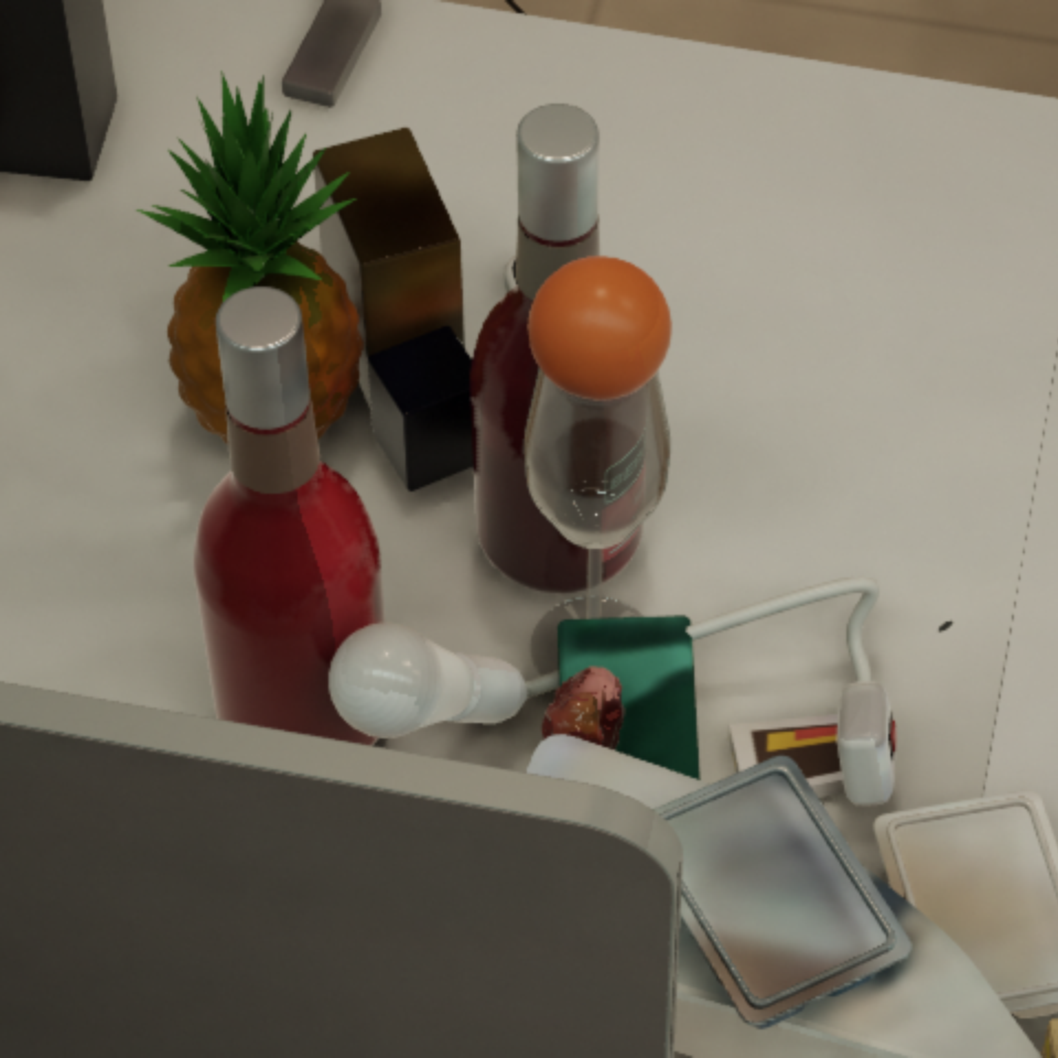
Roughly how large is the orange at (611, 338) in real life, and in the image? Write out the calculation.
Actual span ≈ 5.9 cm
Opposite edges: (548, 276), (651, 378)
Span in pixels = √((651 - 548)² + (378 - 276)²) = 145 px
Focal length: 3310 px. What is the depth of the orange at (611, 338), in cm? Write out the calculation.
Distance from the camera = focal length · actual span / span in pixels = 3310 · 5.9 / 145 = 134.7 cm
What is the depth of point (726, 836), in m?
1.368
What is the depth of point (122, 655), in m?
1.552
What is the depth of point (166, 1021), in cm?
127.8
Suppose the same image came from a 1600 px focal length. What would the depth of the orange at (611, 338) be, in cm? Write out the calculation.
Distance from the camera = focal length · actual span / span in pixels = 1600 · 5.9 / 145 = 65.1 cm
